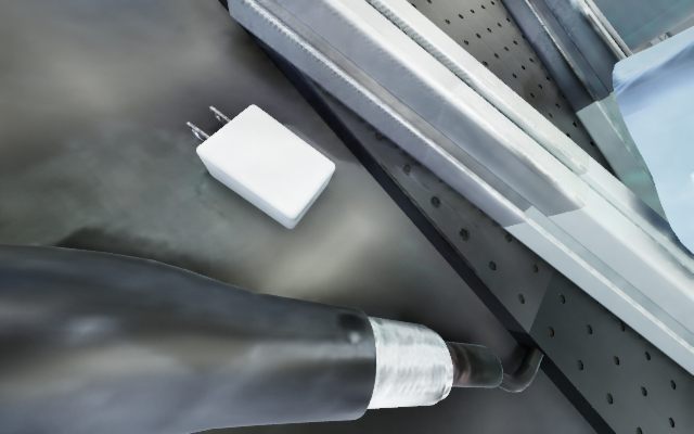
Which one is closer up, the white charger seen at (274, 155) or the surface at (273, 78)? Answer in a sentence.
Answer:
Comparing how far the white charger seen at (274, 155) and the surface at (273, 78) are from the camera, the nearer is the white charger seen at (274, 155).
Depth of the surface at (530, 294) from the viewer (mm)? Answer in a sentence.
Answer:
In camera coordinates, the surface at (530, 294) has a depth of 124 millimetres.
what is distance between the surface at (530, 294) and the surface at (273, 78)
In mm, please. Answer in a sentence.
Answer:
Measured in 3D, the distance from the surface at (530, 294) to the surface at (273, 78) is 204 millimetres.
At what distance from the camera does the surface at (556, 328) appear (mm)? Answer in a sentence.
Answer:
In camera coordinates, the surface at (556, 328) has a depth of 123 millimetres.
Find which of the surface at (378, 348) and the surface at (202, 38) lies farther from the camera. Answer in a sentence.
Answer:
Between the surface at (378, 348) and the surface at (202, 38), the greater distance from the camera belongs to the surface at (202, 38).
